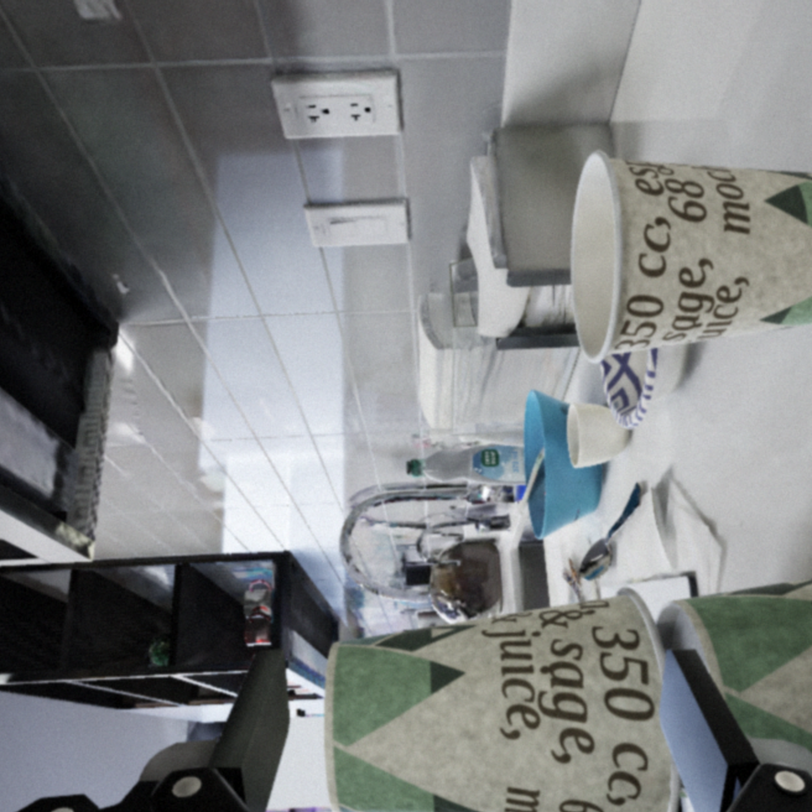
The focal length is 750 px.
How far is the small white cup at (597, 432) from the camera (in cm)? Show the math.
Physical span: about 5.6 cm
Opposite edges: (597, 405), (597, 464)
Span in the image = 464 - 405 = 59 px
Depth = focal length * physical span / span in the image = 750 * 5.6 / 59 = 71.2 cm
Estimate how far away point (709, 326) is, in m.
0.312
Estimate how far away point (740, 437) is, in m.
0.453
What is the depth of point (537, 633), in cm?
26.2
